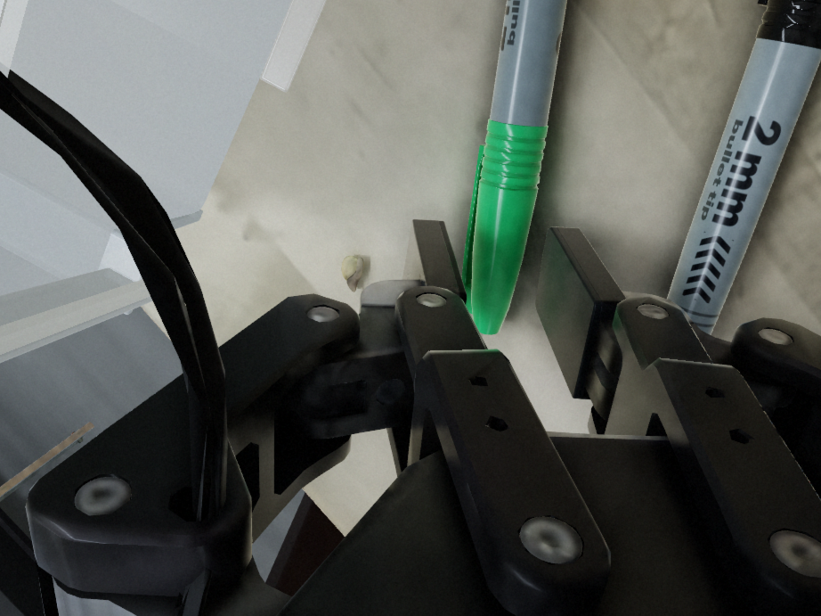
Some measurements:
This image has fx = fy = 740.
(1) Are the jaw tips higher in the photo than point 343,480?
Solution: Yes
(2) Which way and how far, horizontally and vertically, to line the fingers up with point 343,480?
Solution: Left by 35mm, down by 72mm
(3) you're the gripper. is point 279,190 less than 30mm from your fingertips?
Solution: No
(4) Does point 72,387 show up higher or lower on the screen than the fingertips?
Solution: Lower
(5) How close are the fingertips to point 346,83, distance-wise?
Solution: 55mm
